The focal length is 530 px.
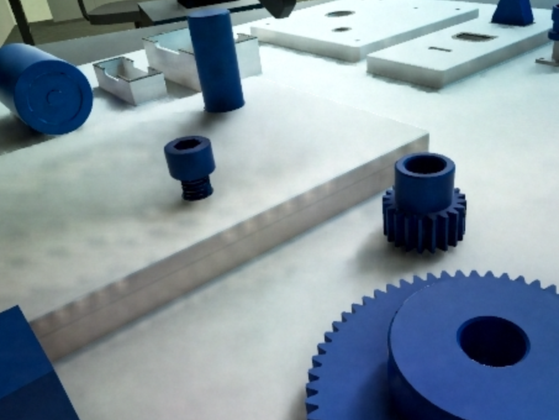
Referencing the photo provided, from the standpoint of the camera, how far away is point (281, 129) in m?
0.185

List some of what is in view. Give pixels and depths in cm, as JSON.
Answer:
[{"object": "large blue cylinder", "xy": [64, 94], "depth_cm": 24.2}, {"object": "small blue bolt", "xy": [190, 158], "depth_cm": 14.0}, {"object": "small blue block", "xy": [521, 11], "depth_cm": 28.4}]

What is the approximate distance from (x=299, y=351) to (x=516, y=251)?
0.207ft

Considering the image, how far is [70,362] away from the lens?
0.119 m

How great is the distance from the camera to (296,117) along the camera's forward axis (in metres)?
0.193

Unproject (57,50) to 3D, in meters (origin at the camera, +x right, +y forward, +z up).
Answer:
(-0.182, 0.443, 0.131)

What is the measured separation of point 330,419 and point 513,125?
0.504 feet

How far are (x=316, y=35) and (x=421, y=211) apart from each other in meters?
0.217

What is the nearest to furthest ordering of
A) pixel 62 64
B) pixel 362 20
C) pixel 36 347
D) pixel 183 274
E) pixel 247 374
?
pixel 36 347
pixel 247 374
pixel 183 274
pixel 62 64
pixel 362 20

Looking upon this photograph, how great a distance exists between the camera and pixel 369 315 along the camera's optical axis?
105 millimetres

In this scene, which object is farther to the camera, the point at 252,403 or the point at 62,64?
the point at 62,64

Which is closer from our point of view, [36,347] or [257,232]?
[36,347]

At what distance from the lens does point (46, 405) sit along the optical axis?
0.270 ft

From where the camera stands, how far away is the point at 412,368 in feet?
0.260

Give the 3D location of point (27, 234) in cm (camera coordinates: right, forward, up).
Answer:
(-6.7, 14.3, -0.6)

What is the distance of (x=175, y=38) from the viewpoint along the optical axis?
1.065ft

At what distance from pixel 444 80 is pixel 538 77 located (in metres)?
0.044

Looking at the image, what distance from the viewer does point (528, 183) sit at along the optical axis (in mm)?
160
